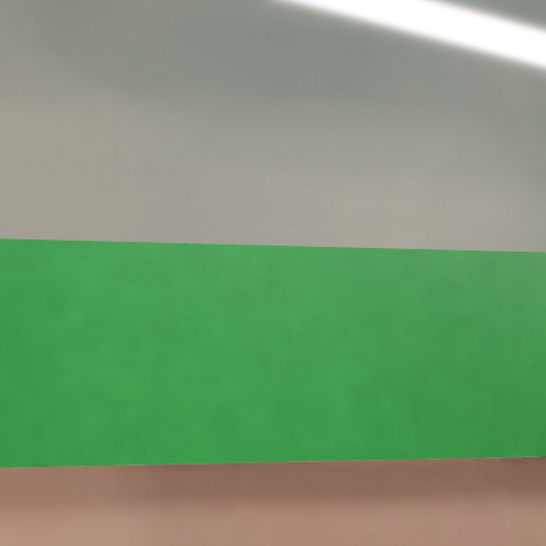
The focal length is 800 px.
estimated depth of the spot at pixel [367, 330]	0.145 metres.
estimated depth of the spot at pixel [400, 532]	0.234 metres.
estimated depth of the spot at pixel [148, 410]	0.136 metres.
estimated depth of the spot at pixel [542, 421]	0.152 metres.
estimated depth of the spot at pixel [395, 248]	0.146 metres.
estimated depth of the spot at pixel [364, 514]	0.232 metres.
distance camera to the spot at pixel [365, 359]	0.144 metres.
